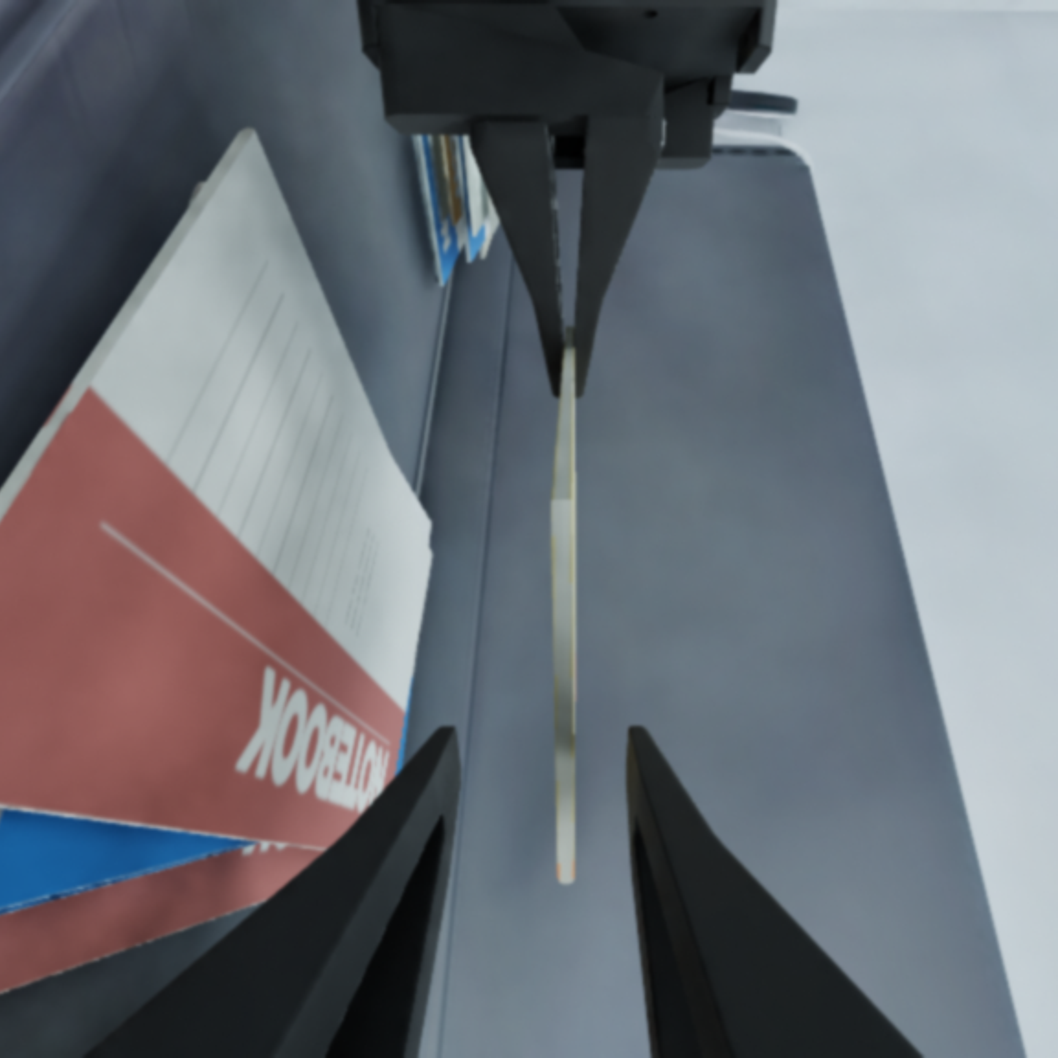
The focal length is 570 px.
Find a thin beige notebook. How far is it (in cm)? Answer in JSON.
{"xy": [561, 559], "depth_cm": 9.2}
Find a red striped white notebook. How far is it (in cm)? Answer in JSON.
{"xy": [239, 550], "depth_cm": 15.9}
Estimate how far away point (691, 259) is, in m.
0.536
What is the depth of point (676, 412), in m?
0.462
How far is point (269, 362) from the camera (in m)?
0.172
